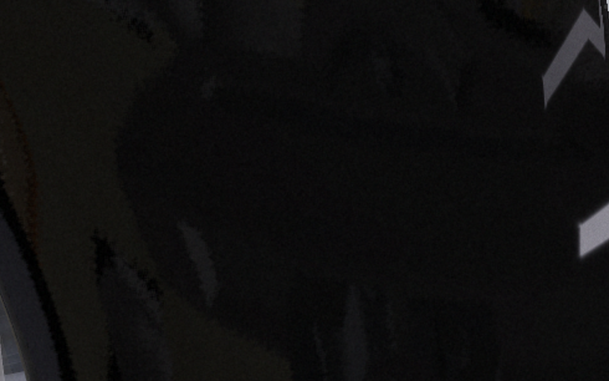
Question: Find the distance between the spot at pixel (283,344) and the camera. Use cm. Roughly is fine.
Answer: about 8 cm

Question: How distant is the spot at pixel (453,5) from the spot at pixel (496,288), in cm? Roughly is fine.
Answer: about 3 cm

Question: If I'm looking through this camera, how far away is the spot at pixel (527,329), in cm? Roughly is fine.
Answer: about 7 cm

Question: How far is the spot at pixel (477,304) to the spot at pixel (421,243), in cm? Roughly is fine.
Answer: about 1 cm

